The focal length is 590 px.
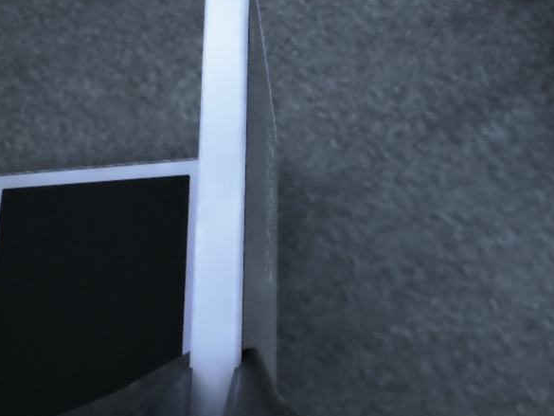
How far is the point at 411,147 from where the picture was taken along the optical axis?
0.230 metres

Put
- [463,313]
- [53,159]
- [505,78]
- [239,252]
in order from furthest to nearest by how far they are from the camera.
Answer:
[53,159] → [505,78] → [463,313] → [239,252]

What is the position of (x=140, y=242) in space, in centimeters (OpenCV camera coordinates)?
(-5.4, 1.4, 23.3)

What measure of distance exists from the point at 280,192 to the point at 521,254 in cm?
9.4

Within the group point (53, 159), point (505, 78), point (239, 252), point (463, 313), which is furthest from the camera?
point (53, 159)

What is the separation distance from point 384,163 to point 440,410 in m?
0.094

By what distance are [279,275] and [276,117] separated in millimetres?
67

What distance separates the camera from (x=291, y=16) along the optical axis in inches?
10.24

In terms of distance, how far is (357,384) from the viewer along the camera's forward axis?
0.685 ft

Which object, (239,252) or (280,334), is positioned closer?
(239,252)

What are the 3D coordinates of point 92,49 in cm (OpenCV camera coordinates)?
(-8.6, -7.3, 27.9)

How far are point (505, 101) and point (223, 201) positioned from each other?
0.528 feet

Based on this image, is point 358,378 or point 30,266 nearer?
point 358,378

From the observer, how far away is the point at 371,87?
242mm

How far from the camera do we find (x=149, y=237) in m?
0.233

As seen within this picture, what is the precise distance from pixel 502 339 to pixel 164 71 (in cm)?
17.9

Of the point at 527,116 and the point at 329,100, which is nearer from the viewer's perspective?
the point at 527,116

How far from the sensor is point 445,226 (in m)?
0.219

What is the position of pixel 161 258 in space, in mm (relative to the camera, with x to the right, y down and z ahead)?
(-45, 20, 229)

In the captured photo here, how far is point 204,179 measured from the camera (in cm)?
10.6

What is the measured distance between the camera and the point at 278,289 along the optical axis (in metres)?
0.225

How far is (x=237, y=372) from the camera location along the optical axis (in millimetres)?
91

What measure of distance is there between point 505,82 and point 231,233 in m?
0.168
